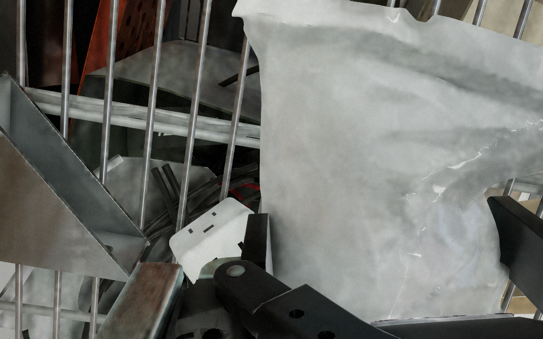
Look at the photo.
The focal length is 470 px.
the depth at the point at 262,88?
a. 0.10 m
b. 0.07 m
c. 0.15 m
c

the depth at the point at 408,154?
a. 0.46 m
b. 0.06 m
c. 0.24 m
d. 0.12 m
d

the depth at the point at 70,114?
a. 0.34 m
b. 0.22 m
b

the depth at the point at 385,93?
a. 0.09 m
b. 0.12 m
b

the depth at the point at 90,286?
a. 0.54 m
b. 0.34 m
b

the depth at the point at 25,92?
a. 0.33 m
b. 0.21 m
b

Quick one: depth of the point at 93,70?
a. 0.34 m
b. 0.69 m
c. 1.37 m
a

